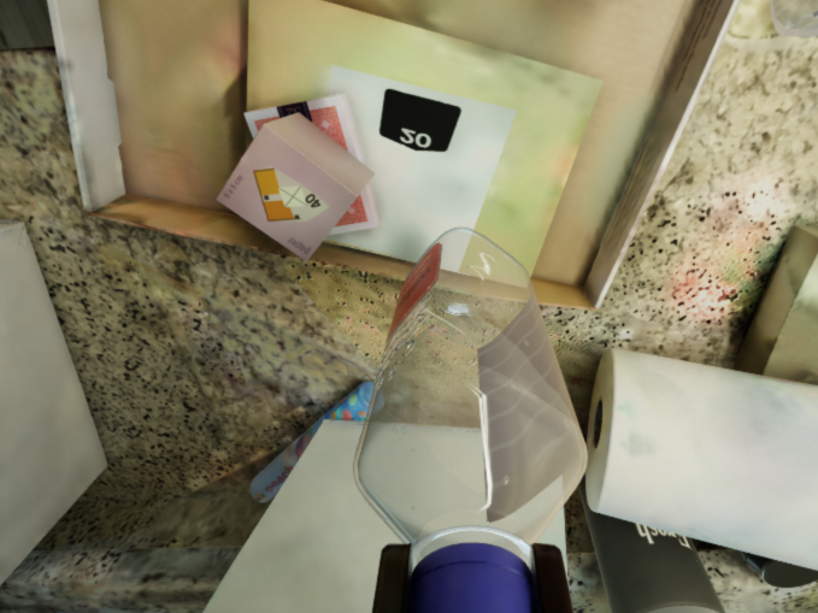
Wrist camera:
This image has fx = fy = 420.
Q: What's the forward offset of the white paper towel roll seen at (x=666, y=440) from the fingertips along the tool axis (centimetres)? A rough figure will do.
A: ~15 cm.
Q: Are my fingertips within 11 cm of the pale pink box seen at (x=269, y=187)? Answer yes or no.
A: No.
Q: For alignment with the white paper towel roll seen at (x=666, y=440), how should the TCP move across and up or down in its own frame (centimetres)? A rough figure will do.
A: 14 cm right and 12 cm down.
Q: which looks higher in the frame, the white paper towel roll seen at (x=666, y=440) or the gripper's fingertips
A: The white paper towel roll seen at (x=666, y=440).
